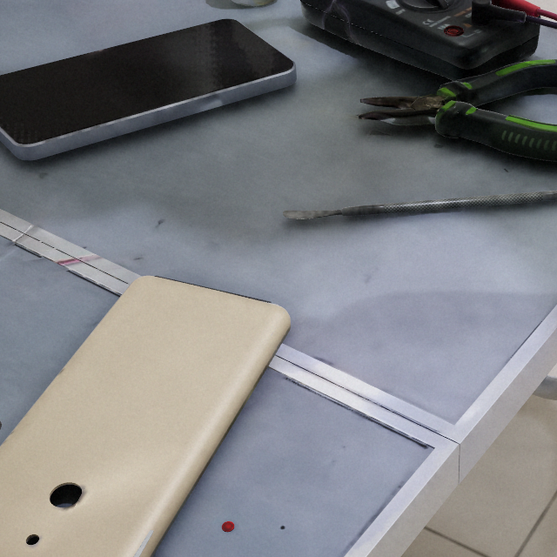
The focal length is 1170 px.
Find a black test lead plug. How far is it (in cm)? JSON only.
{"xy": [488, 10], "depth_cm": 59.1}
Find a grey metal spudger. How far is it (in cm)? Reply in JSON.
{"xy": [387, 209], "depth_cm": 52.1}
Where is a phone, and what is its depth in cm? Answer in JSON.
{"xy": [90, 90], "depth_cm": 58.9}
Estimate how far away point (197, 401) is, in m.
0.424
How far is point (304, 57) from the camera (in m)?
0.635
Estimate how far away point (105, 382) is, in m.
0.432
